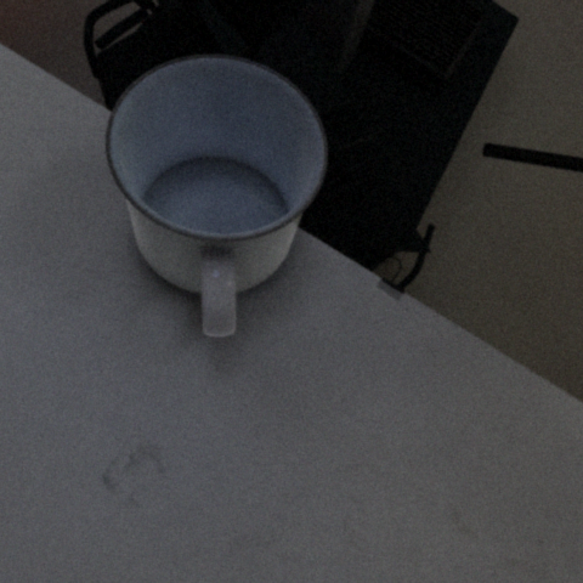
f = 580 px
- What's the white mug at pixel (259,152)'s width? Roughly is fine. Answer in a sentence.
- In reality, the white mug at pixel (259,152) is 4 inches wide.
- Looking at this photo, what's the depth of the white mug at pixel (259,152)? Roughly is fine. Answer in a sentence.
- From the viewpoint of this photo, the white mug at pixel (259,152) is 15 inches away.
